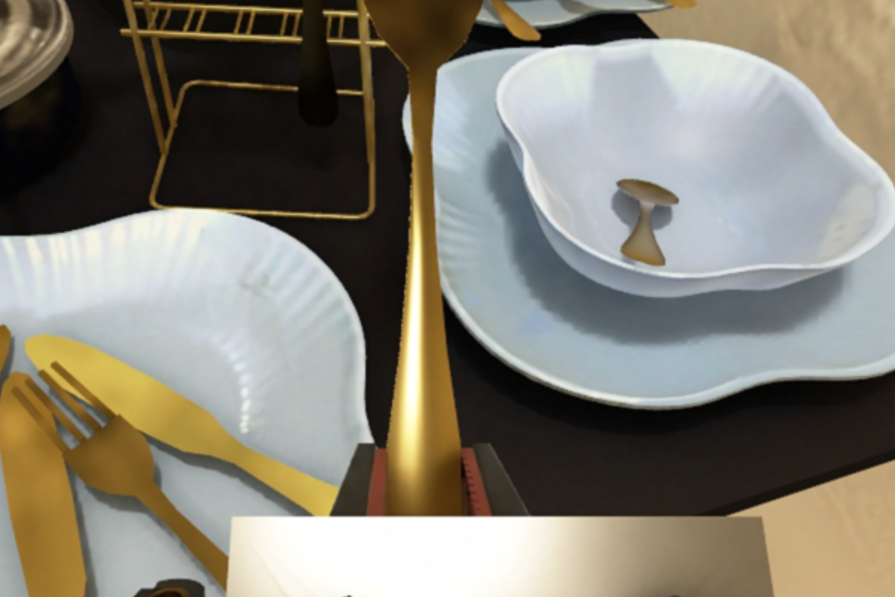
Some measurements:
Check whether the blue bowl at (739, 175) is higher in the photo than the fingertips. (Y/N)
Y
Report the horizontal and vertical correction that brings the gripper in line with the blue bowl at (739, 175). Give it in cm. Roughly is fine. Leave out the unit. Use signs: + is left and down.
-18, -9
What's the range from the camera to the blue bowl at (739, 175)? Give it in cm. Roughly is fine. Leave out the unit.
38
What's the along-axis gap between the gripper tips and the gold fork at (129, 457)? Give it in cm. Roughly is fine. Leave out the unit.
8
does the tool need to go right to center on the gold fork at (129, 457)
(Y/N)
N
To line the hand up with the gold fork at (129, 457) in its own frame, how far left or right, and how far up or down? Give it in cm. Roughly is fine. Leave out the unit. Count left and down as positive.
11, 2
